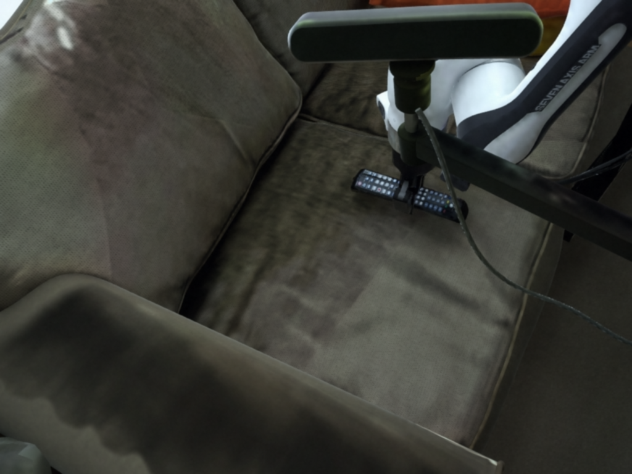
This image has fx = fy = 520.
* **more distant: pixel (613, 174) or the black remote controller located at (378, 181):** Pixel (613, 174)
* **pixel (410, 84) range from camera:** 40.1 centimetres
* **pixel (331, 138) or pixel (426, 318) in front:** Pixel (426, 318)
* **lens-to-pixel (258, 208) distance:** 103.2 centimetres
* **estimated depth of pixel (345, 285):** 92.3 centimetres
